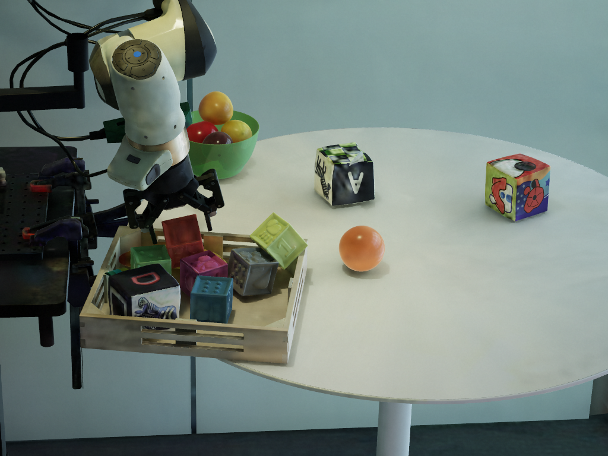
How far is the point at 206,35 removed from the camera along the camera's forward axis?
93.51 inches

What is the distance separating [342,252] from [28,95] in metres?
0.618

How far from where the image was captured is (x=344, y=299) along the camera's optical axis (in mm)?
2515

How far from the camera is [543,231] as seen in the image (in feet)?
8.956

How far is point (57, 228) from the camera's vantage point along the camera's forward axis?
8.801 ft

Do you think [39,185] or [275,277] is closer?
[275,277]

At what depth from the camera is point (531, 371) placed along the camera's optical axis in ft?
7.707

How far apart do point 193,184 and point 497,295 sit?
50.1 cm

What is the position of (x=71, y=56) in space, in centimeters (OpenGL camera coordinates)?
(-30.4, 22.5, -215.6)

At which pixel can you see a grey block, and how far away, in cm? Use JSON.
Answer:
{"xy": [244, 269], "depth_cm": 247.6}

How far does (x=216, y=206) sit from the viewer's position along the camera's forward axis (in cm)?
247.9

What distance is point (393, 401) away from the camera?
7.476 feet

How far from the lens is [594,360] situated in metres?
2.380

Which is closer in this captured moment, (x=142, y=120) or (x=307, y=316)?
(x=142, y=120)

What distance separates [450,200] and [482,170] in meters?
0.140

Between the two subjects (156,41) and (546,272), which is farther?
(546,272)

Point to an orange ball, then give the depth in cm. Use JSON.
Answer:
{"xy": [358, 249], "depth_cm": 255.0}

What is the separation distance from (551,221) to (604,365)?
44.7cm

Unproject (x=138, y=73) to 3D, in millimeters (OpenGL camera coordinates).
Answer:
(-227, 213, -2263)
